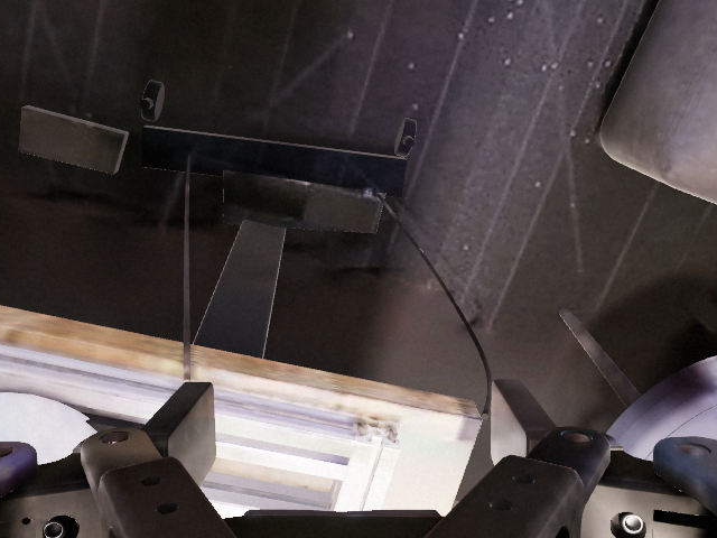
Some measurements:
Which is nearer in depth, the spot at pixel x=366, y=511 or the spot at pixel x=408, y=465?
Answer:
The nearer one is the spot at pixel x=366, y=511.
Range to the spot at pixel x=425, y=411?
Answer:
Around 19.6 inches.
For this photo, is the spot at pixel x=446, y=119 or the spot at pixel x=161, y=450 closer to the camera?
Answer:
The spot at pixel x=161, y=450 is in front.
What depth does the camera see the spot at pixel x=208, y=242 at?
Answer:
Roughly 51.6 inches.
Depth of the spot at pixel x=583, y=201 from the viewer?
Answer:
Roughly 52.0 inches from the viewpoint.
